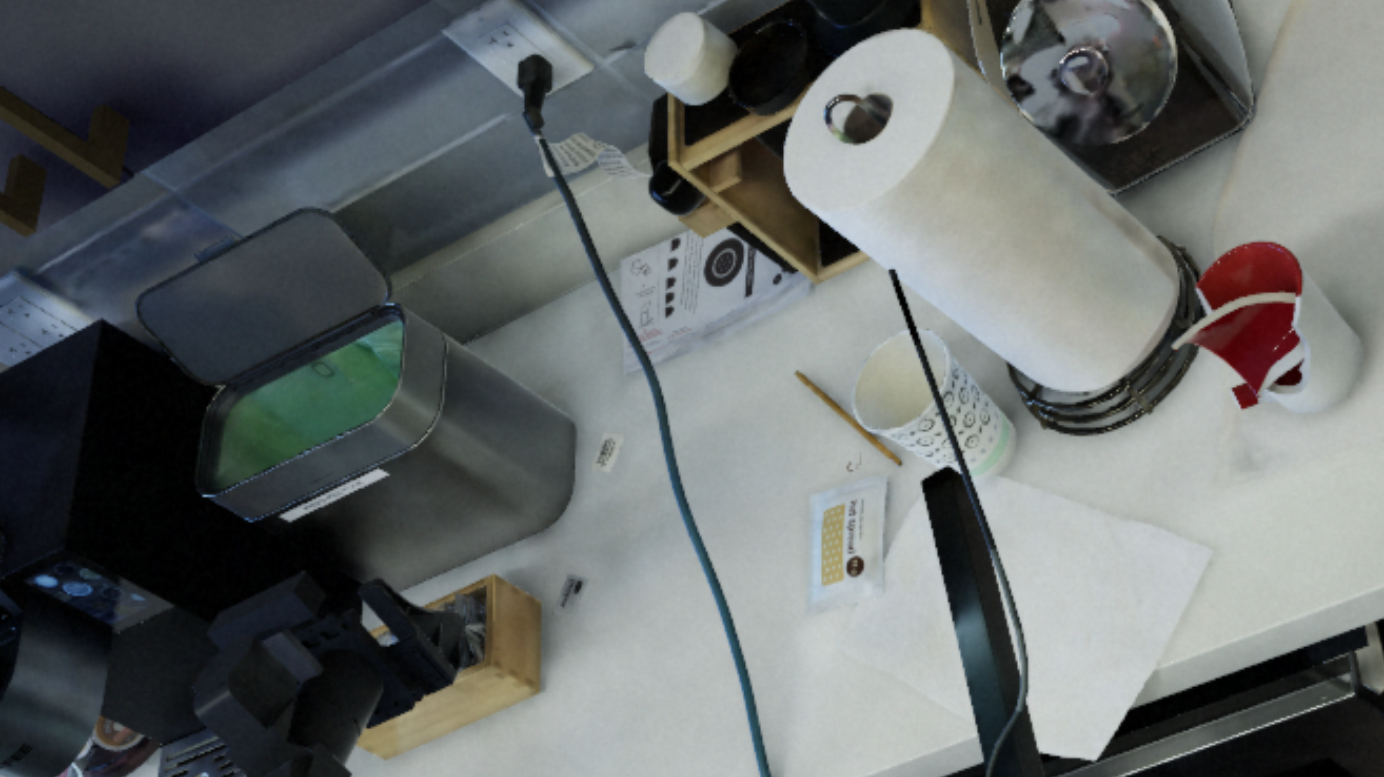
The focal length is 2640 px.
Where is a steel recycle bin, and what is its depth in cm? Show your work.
Position in the image: (424, 460)
Opposite edges: (174, 274), (497, 551)
Size in pixels = sqrt((497 - 174)**2 + (551 - 274)**2) = 426 px
Real size ~ 36.1 cm
Depth = focal length * real size / size in pixels = 2640 * 36.1 / 426 = 223.7 cm
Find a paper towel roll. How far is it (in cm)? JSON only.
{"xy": [923, 180], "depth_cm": 174.0}
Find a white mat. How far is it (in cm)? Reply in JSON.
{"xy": [1334, 146], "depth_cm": 195.3}
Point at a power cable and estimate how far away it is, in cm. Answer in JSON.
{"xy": [662, 405], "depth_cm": 207.6}
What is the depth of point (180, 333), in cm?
226.8
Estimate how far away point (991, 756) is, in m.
1.267
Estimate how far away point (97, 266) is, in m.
2.396
